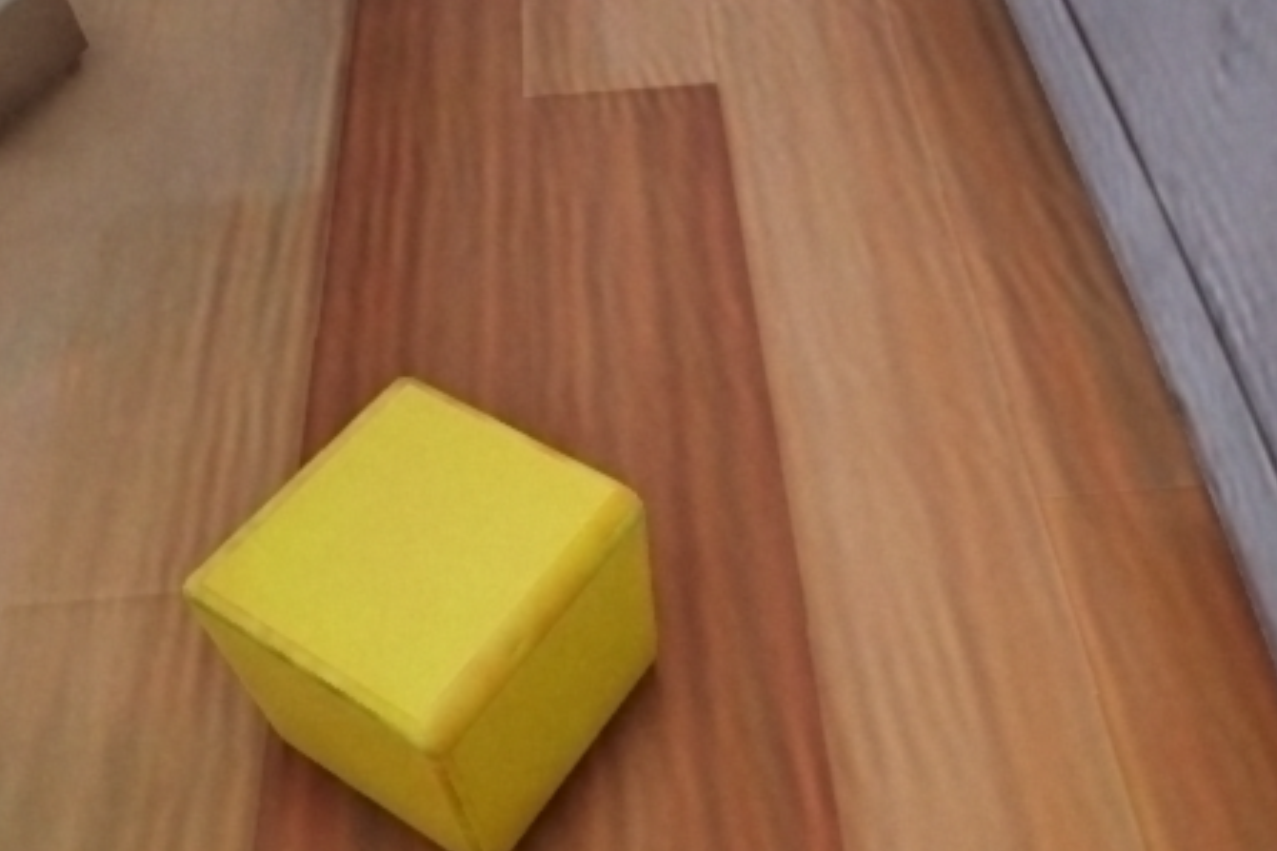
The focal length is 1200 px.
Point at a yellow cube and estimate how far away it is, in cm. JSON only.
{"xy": [512, 564], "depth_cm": 10.1}
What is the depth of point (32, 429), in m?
0.150
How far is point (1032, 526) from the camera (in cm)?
13.8
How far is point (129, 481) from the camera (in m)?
0.145
